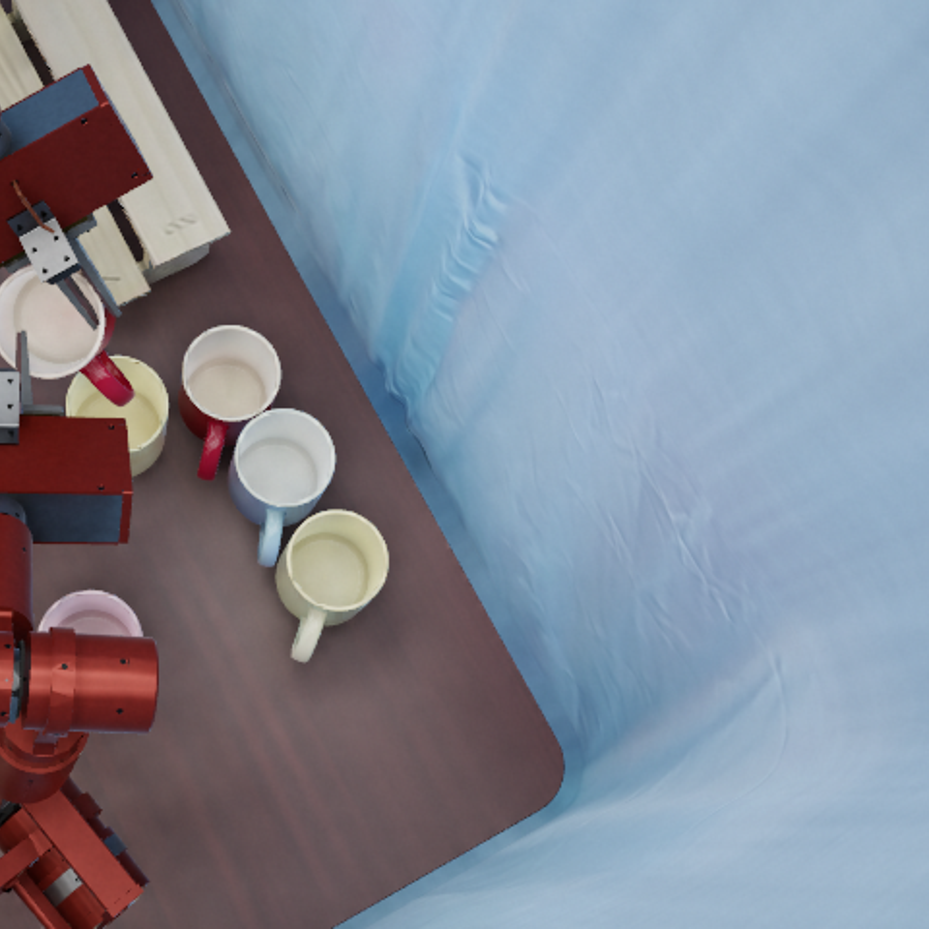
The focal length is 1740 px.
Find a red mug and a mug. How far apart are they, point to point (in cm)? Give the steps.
Red mug: pixel (242, 388), depth ≈ 149.4 cm
Mug: pixel (333, 579), depth ≈ 146.7 cm
Difference in the image plane ≈ 18.0 cm
Depth difference = 149.4 − 146.7 = 2.7 cm
Distance = √(difference in the image plane² + depth difference²) = √(18.0² + 2.7²) = 18.2 cm
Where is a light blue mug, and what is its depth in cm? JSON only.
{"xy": [273, 494], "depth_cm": 147.7}
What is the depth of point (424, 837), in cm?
143.8
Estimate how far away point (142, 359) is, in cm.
149.7
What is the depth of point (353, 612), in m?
1.405
